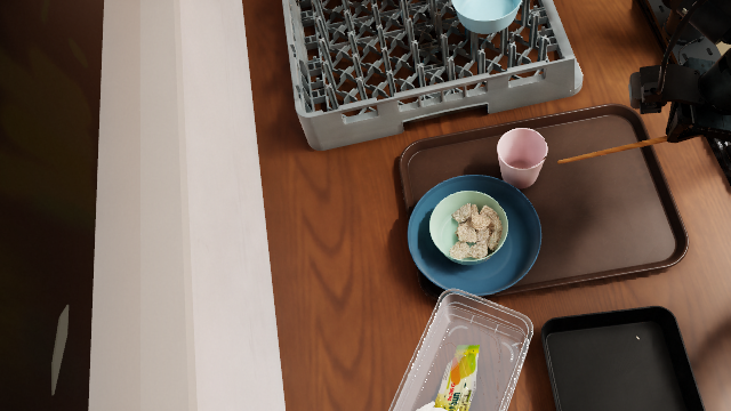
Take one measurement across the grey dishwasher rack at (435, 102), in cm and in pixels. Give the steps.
Physical size ≈ 50.2 cm
Edge pixels: (291, 76), (568, 42)
Size in pixels = √((568 - 291)² + (76 - 42)²) = 279 px
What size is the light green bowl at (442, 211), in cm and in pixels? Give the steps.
Physical size ≈ 11.8 cm
Edge pixels: (442, 253), (495, 199)
Size in pixels = √((495 - 442)² + (253 - 199)²) = 76 px
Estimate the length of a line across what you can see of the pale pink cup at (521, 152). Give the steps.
Physical size ≈ 9.8 cm
Edge pixels: (521, 127), (521, 188)
Size in pixels = 188 - 127 = 61 px
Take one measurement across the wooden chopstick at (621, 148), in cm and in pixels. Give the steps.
Physical size ≈ 15.0 cm
Edge pixels: (557, 163), (666, 138)
Size in pixels = √((666 - 557)² + (163 - 138)²) = 112 px
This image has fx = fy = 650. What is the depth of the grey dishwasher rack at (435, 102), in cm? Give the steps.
Distance = focal length × physical size / size in pixels = 650 × 50.2 / 279 = 117.0 cm
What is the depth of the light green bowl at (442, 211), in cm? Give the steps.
Distance = focal length × physical size / size in pixels = 650 × 11.8 / 76 = 100.9 cm
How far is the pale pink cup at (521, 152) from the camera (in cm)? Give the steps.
Distance = focal length × physical size / size in pixels = 650 × 9.8 / 61 = 104.4 cm
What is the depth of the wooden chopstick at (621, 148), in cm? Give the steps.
Distance = focal length × physical size / size in pixels = 650 × 15.0 / 112 = 87.1 cm
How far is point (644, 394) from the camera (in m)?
0.90
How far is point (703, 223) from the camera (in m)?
1.00
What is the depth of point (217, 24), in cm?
109.9
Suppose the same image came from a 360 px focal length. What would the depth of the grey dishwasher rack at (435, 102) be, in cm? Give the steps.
Distance = focal length × physical size / size in pixels = 360 × 50.2 / 279 = 64.8 cm
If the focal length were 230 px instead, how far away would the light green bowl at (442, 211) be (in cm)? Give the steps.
Distance = focal length × physical size / size in pixels = 230 × 11.8 / 76 = 35.7 cm
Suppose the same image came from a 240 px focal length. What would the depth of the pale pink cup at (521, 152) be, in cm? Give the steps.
Distance = focal length × physical size / size in pixels = 240 × 9.8 / 61 = 38.6 cm
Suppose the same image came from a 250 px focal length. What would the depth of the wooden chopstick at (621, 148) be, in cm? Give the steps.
Distance = focal length × physical size / size in pixels = 250 × 15.0 / 112 = 33.5 cm
